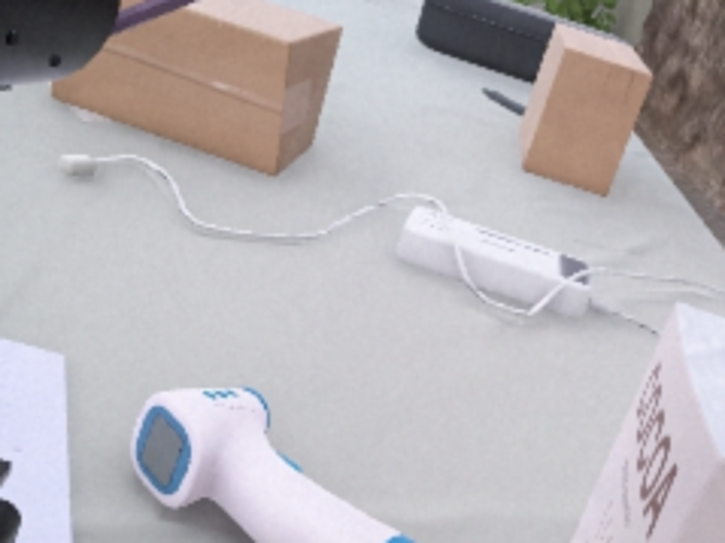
Is the distance from the camera to the spot at (119, 125) smaller than the distance from the camera to the brown cardboard box at (574, 116)? Answer: yes
Estimate the distance from the camera to the spot at (344, 520). Measure in mm. Reply in plain English. Answer: Around 492 mm.
Is the spot at (277, 395) out past 370 mm from the camera? Answer: yes
Which is at a greater distance from the camera, the spot at (553, 222) or the spot at (423, 362)? Reply in plain English. Answer: The spot at (553, 222) is the farther one.
In this picture, how far from the camera is the spot at (574, 414)? Measure in mm. Reply in plain English. Answer: The depth is 752 mm.
quick q: the spot at (307, 56) under 2200 mm from the cam? Answer: yes
Please compute the straight-line distance between the spot at (553, 222) and the brown cardboard box at (574, 116). Measure in mm. Reply in plain English. Answer: My estimate is 193 mm.
